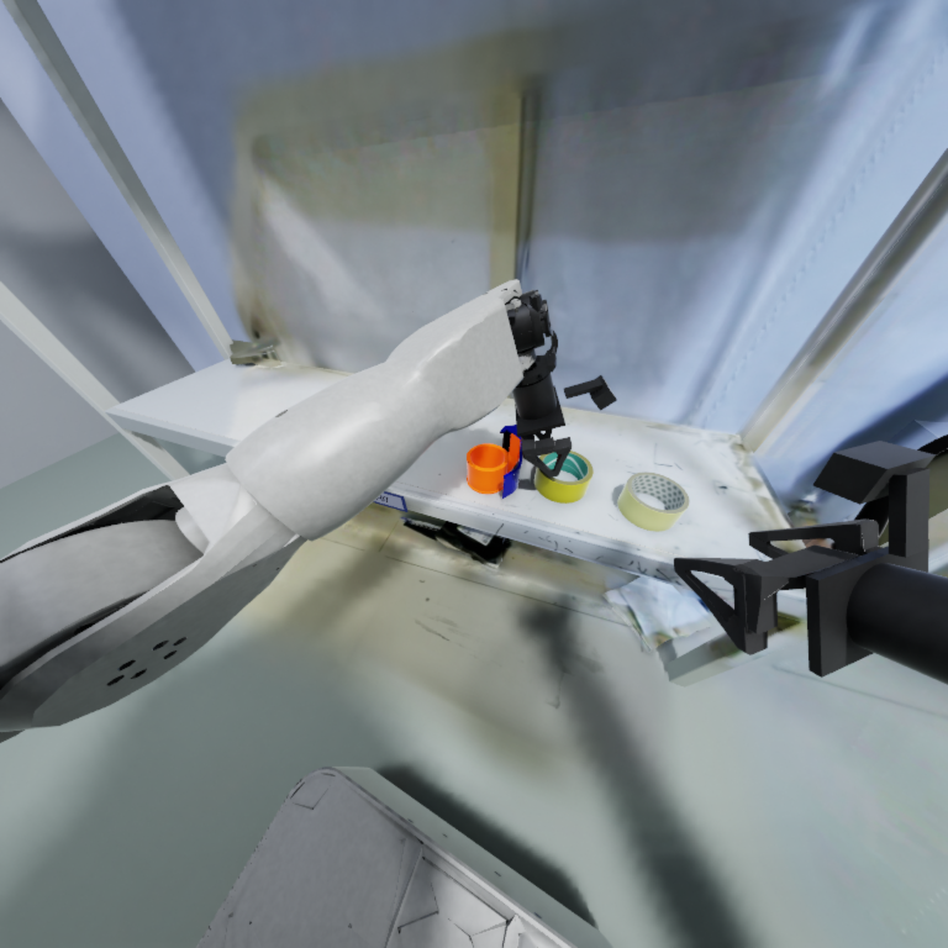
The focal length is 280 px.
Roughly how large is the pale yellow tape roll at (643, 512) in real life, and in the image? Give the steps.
Real size ~ 9.9 cm
Edges: (640, 528), (666, 476)
Apparent size = sqrt((666 - 640)**2 + (528 - 476)**2) = 58 px
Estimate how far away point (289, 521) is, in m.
0.206
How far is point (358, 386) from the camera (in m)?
0.231
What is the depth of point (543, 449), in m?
0.391
